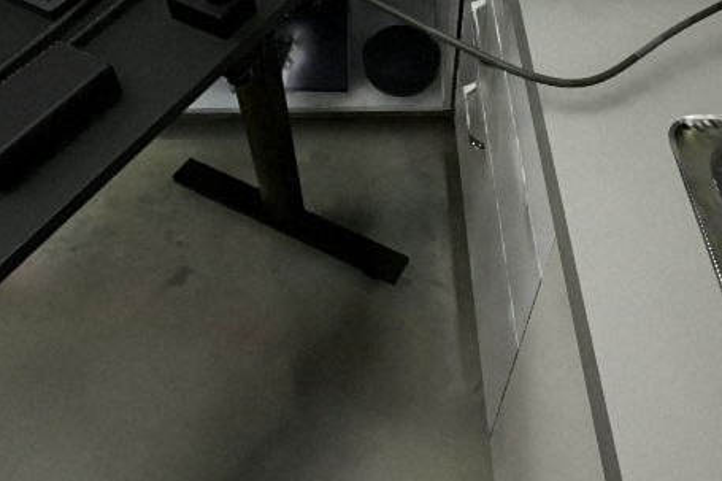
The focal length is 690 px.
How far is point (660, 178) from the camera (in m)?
0.61
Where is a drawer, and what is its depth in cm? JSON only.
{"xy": [510, 154], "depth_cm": 100.4}
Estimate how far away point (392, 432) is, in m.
1.39
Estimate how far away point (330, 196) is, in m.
1.74
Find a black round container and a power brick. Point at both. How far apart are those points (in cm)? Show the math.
Black round container: pixel (394, 46), depth ≈ 171.3 cm
Power brick: pixel (34, 99), depth ≈ 54.0 cm
Gap in the image plane ≈ 36.6 cm
Depth gap = 171.3 − 54.0 = 117.3 cm
Distance = √(gap in the image plane² + depth gap²) = √(36.6² + 117.3²) = 122.9 cm
